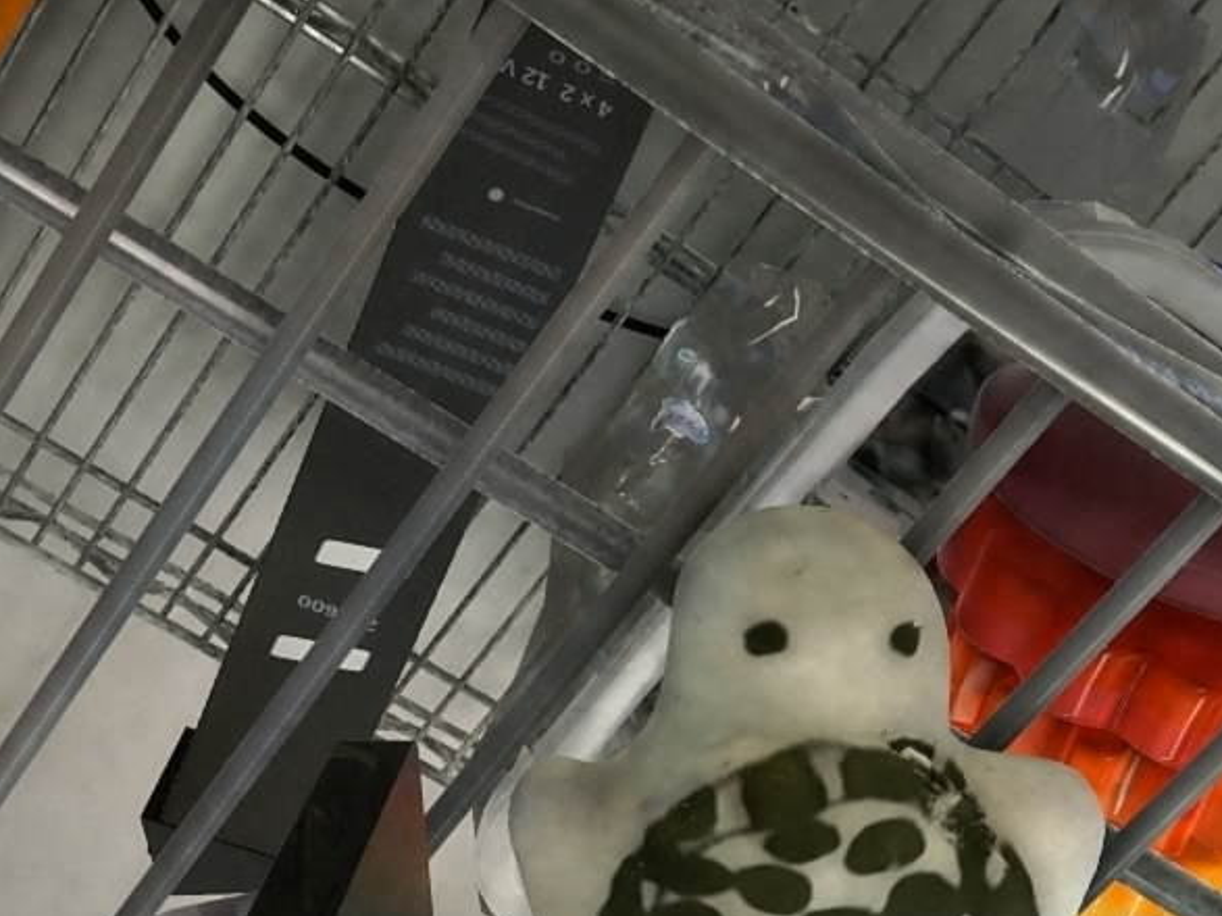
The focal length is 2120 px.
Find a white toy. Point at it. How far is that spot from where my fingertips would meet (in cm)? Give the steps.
Where the fingertips would meet: at (866, 763), depth ~ 22.0 cm
White toy: at (808, 750), depth ~ 19.5 cm
Ahead = object depth - fingertip depth = 19.5 - 22.0 = -2.5 cm
Right of the fingertips ~ -0.5 cm
Down from the fingertips ~ -0.4 cm
Straight-line distance = sqrt(ahead**2 + right**2 + down**2) = sqrt((-2.5)**2 + (-0.5)**2 + (-0.4)**2) = 2.6 cm
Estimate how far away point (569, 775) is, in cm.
19.9
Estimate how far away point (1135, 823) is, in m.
0.223
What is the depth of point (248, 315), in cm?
19.8
